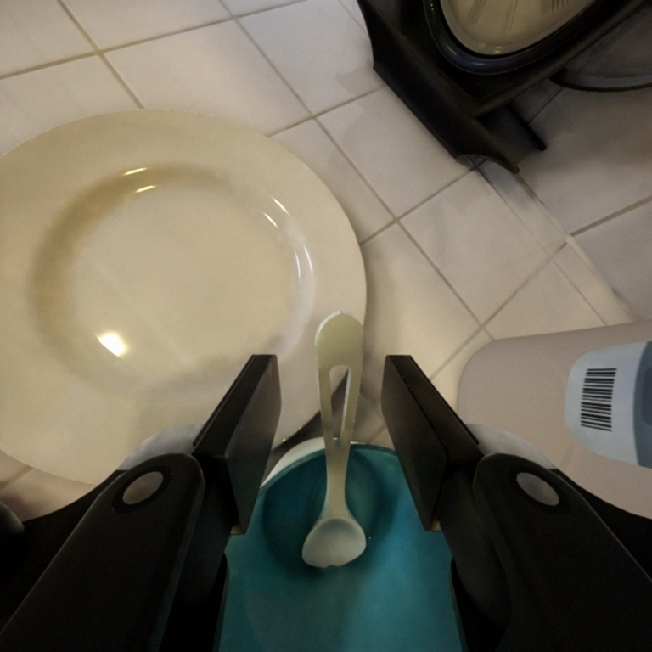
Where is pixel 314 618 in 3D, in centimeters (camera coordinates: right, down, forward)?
(-0.5, 13.5, 10.3)

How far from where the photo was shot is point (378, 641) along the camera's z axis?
9.4cm

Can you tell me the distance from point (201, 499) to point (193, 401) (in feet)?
0.34

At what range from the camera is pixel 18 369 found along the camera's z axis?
0.10 meters

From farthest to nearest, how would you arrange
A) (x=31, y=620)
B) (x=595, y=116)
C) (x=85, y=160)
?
(x=595, y=116), (x=85, y=160), (x=31, y=620)

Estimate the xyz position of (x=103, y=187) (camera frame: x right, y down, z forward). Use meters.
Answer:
(-0.130, -0.081, 0.130)

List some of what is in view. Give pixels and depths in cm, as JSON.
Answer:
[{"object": "spoon", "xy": [338, 549], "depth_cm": 12.3}]

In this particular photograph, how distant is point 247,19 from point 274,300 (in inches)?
10.09

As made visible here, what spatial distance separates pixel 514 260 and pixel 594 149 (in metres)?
0.09

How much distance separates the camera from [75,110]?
0.493ft

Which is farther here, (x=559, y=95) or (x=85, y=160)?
(x=559, y=95)

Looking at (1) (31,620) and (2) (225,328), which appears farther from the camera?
(2) (225,328)

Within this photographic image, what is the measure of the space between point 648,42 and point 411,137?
137mm

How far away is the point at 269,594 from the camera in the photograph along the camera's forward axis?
4.01 inches

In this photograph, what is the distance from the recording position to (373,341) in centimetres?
16.1

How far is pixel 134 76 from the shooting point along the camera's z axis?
0.16m

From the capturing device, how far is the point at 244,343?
0.446 ft

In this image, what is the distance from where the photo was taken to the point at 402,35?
0.591ft
